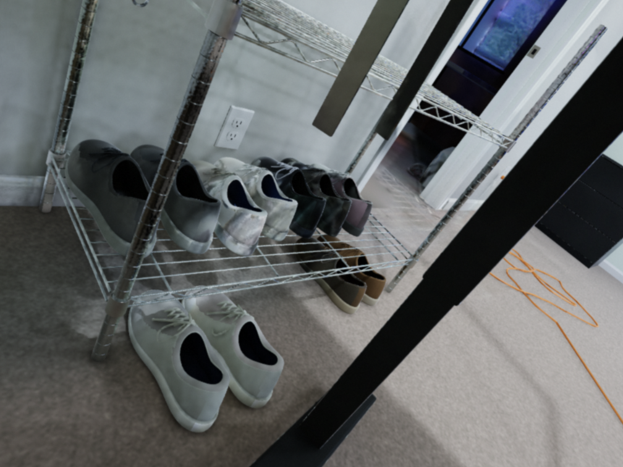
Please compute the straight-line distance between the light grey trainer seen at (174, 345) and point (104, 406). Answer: around 5 in
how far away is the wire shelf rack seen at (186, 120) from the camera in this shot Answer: around 18 in
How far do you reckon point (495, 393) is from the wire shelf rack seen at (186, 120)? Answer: around 45 in
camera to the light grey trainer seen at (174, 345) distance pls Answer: around 26 in
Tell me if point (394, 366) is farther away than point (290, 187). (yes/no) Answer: no
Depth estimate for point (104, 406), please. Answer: around 24 in
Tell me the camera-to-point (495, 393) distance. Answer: around 46 in
